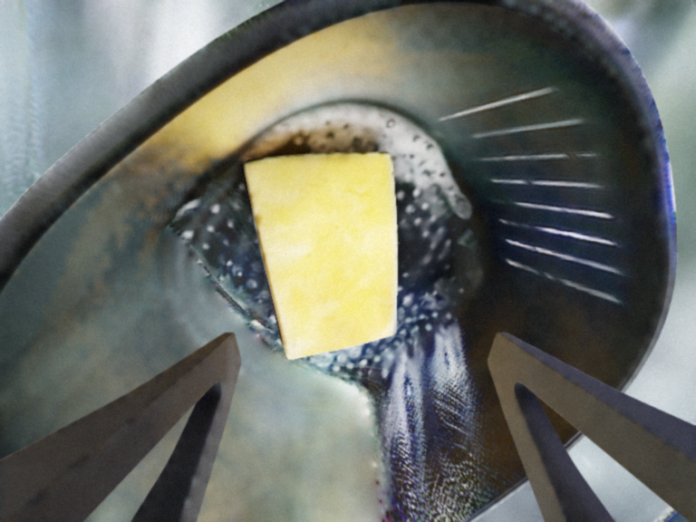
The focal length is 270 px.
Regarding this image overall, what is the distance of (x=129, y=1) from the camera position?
4.50 inches

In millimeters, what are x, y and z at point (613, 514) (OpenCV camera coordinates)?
(149, 142, 153)

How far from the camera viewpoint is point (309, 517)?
0.146m

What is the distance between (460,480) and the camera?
0.152m

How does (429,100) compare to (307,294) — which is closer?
(429,100)

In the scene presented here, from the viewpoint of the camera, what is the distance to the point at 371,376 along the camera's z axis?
0.731ft

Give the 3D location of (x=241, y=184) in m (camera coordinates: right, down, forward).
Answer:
(-0.058, -0.042, 0.149)

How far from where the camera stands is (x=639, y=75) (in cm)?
7.0

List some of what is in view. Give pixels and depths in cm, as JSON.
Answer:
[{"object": "yellow sponge", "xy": [340, 288], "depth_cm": 15.7}]

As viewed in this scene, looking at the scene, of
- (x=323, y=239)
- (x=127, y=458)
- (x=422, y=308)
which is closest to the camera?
(x=127, y=458)

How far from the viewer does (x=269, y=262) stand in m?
0.142

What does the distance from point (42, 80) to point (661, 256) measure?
23.9 centimetres

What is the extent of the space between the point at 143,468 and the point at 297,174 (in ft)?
0.454

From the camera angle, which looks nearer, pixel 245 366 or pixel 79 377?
pixel 79 377

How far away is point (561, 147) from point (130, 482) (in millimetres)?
201

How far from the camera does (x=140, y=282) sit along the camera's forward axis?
5.09 inches

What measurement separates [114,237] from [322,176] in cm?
8.7

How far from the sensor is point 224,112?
6.8 cm
